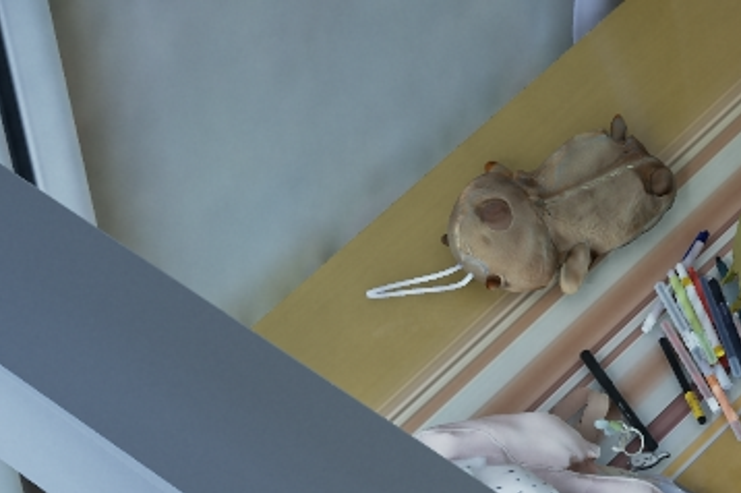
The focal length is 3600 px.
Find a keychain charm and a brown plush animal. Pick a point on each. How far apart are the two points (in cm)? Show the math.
Keychain charm: at (646, 462), depth ≈ 360.9 cm
Brown plush animal: at (597, 208), depth ≈ 378.7 cm
Offset across the image ≈ 26.7 cm
Depth offset = 378.7 - 360.9 = 17.8 cm
Straight-line distance = √(offset across the image² + depth offset²) = √(26.7² + 17.8²) = 32.1 cm
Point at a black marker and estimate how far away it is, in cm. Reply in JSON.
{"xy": [593, 365], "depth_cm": 369.2}
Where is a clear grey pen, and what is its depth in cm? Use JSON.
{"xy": [679, 324], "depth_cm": 371.0}
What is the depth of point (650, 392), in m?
3.68
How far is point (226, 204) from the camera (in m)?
3.80
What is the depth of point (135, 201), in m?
3.68
